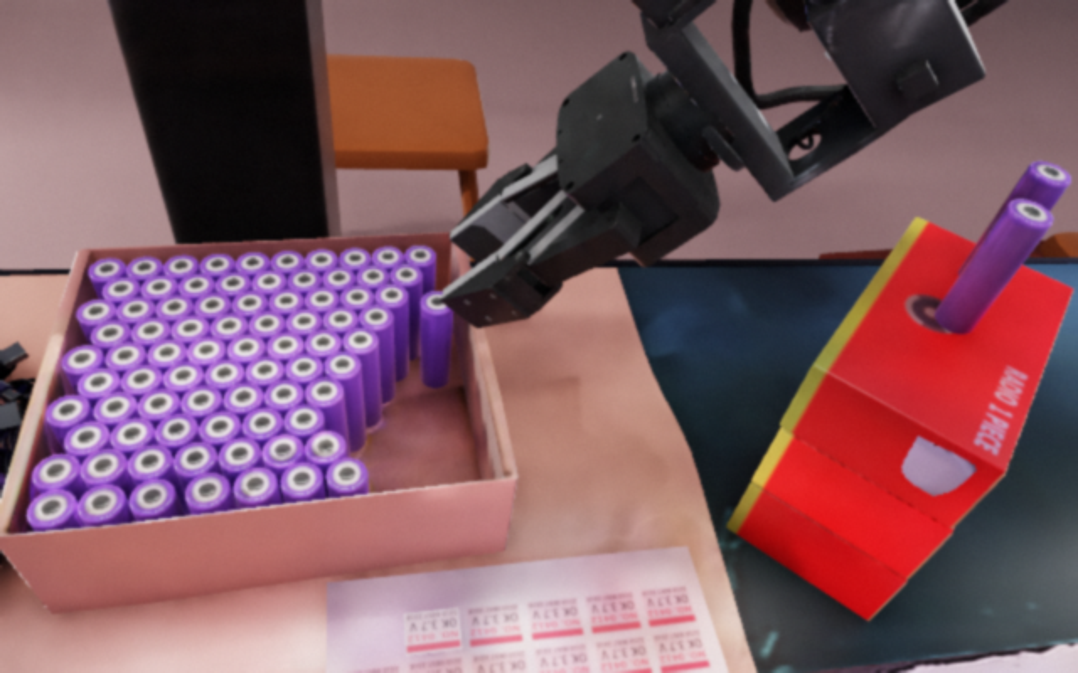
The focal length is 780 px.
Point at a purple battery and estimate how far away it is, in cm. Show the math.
Pixel: (996, 261)
Endpoints: (946, 330), (1037, 203)
Apparent size = sqrt((1037 - 946)**2 + (330 - 203)**2) = 156 px
Physical size ~ 6.6 cm
Depth = focal length * physical size / apparent size = 780 * 6.6 / 156 = 33.0 cm
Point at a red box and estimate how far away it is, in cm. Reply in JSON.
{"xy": [888, 344], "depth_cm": 34.8}
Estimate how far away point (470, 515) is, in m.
0.37
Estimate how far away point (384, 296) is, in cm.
42.3
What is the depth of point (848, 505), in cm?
36.4
